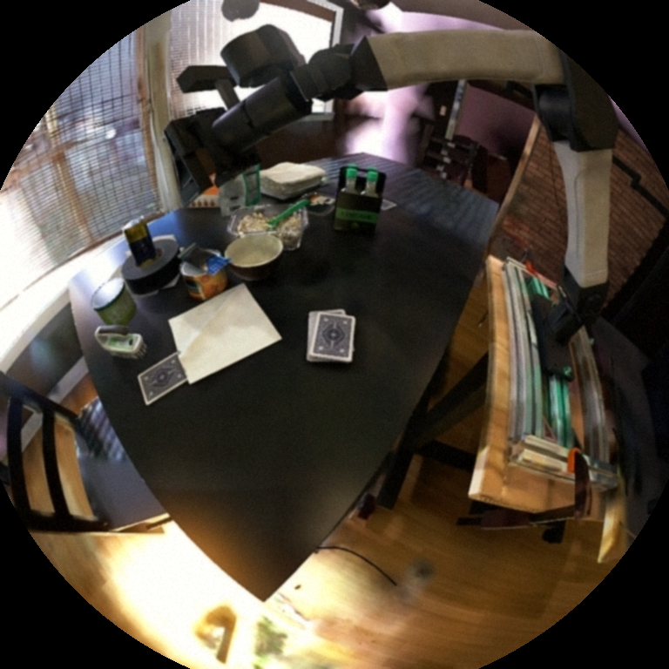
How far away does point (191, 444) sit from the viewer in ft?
0.916

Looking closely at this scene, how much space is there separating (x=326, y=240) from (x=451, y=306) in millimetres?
335

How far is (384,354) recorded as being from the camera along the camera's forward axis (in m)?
0.400

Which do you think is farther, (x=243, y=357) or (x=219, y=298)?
(x=219, y=298)

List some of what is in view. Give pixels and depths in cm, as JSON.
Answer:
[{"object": "playing card", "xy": [334, 332], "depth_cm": 40.0}, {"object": "chair", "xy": [101, 476], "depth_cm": 40.2}, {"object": "bowl", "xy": [257, 266], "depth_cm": 41.2}, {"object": "white paper sheet", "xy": [229, 321], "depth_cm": 40.7}]

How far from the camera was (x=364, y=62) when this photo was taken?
0.120 meters

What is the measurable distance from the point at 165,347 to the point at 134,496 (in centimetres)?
45.8

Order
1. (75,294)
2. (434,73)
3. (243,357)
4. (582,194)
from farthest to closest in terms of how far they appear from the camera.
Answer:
(75,294) > (243,357) > (582,194) > (434,73)

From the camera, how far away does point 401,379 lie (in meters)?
0.373

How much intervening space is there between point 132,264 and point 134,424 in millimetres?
370

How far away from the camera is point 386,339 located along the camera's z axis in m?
0.419

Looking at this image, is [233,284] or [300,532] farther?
[233,284]

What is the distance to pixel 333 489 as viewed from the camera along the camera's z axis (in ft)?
0.881

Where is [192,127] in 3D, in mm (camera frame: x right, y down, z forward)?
(-166, -242, 189)

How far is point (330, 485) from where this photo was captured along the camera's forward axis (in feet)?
0.890

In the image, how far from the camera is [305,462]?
287mm

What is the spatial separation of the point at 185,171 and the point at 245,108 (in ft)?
0.354

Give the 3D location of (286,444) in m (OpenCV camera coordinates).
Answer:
(-0.062, 0.142, 0.299)
